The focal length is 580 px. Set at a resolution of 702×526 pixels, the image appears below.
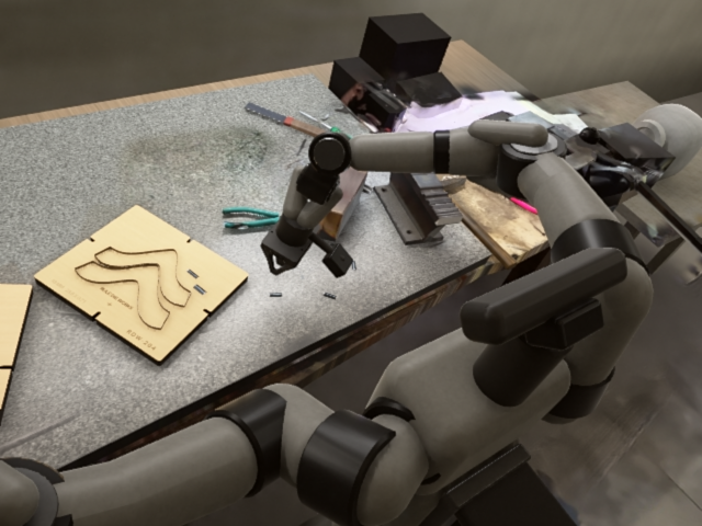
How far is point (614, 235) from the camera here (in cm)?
60.3

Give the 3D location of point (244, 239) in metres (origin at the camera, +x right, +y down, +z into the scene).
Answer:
(-0.209, -0.046, 1.134)

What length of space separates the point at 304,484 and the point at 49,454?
0.47 meters

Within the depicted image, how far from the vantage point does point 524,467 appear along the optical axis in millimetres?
649

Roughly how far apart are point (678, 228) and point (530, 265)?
589mm

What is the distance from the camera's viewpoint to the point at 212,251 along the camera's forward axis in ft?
3.51

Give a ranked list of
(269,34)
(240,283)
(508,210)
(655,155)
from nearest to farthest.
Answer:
1. (240,283)
2. (508,210)
3. (655,155)
4. (269,34)

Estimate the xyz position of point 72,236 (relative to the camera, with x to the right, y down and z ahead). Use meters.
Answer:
(-0.500, -0.048, 1.044)

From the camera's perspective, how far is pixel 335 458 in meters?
0.50

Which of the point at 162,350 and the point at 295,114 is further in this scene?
the point at 295,114

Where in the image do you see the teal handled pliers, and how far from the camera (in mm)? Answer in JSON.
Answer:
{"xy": [269, 223], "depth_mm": 1159}

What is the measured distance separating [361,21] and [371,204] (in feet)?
3.73

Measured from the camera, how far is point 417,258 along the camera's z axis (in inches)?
47.69

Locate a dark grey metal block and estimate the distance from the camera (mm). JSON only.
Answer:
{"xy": [407, 193], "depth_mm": 1267}

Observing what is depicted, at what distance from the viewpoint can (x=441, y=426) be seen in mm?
527

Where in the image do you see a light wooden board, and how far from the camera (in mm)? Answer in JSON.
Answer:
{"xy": [119, 273], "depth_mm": 990}

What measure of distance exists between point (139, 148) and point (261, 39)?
89.0 cm

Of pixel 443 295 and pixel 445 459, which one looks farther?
pixel 443 295

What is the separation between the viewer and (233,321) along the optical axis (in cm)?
100.1

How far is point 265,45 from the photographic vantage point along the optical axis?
77.94 inches
